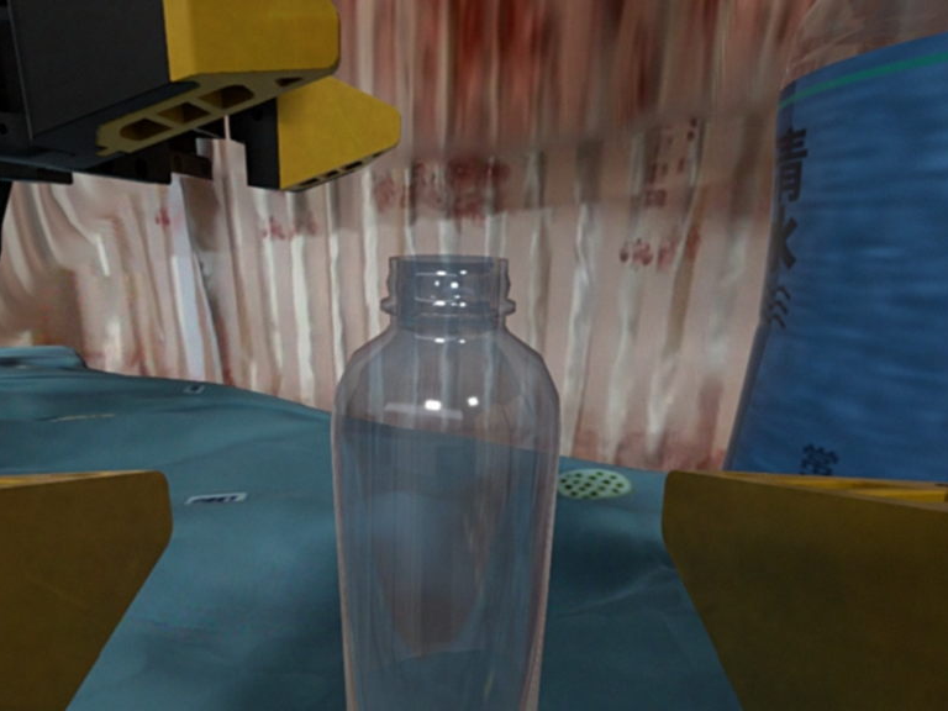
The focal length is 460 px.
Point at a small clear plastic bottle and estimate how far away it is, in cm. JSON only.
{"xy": [440, 426], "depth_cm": 8.1}
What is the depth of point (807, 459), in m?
0.14
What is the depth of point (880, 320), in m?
0.12
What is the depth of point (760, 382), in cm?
15.4
